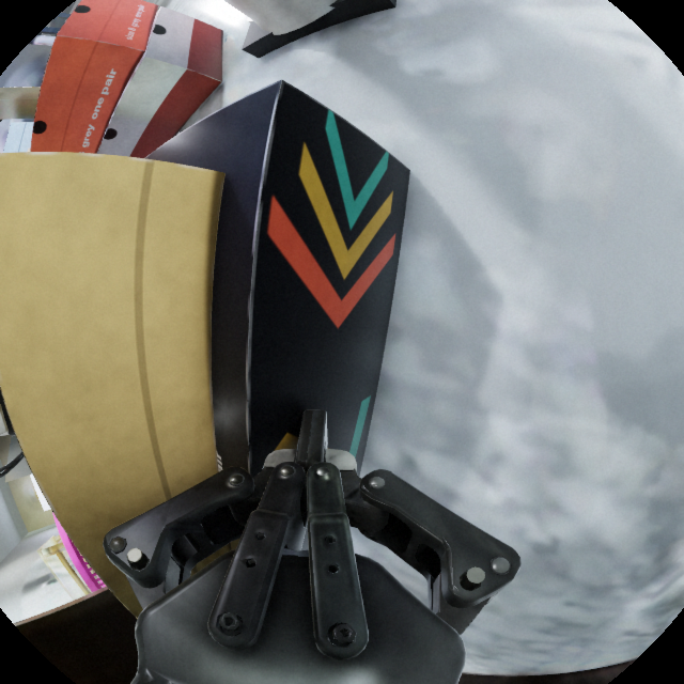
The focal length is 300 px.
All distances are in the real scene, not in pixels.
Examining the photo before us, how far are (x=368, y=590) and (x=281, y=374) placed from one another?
8.6 centimetres

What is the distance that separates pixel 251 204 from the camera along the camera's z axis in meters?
0.089

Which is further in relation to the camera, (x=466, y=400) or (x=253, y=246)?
(x=466, y=400)

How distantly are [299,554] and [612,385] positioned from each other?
0.174m

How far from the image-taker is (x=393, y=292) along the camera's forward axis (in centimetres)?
18.7

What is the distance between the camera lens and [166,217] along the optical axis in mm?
83

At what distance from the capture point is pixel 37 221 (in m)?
0.047

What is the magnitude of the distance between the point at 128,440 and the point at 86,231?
0.252ft

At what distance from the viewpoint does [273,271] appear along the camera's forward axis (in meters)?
0.101

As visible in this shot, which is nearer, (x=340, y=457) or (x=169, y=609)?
(x=169, y=609)

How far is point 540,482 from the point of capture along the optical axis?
148 mm

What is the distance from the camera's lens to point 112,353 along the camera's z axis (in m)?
0.080

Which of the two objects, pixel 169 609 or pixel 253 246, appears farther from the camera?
pixel 253 246

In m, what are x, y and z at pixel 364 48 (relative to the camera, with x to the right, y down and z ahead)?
(0.019, -0.237, 0.157)

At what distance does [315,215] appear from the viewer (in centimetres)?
11.0

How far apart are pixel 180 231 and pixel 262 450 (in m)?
0.094

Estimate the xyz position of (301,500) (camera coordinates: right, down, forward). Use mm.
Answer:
(-15, 58, 98)
